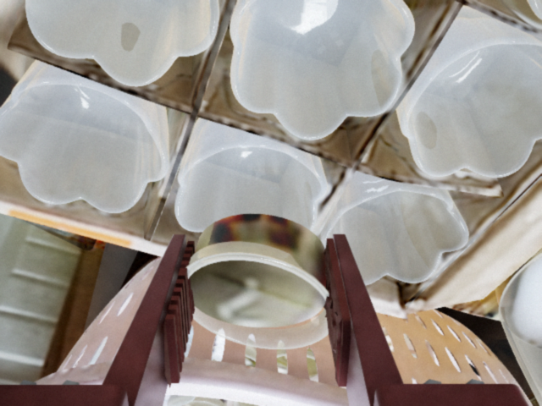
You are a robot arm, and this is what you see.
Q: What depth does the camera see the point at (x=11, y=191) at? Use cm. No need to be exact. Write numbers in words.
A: Twenty centimetres.
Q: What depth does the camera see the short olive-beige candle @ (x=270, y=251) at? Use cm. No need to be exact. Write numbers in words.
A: Sixteen centimetres.
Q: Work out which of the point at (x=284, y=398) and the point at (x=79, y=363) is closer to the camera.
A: The point at (x=284, y=398).
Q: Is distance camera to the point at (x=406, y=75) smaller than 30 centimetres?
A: Yes.
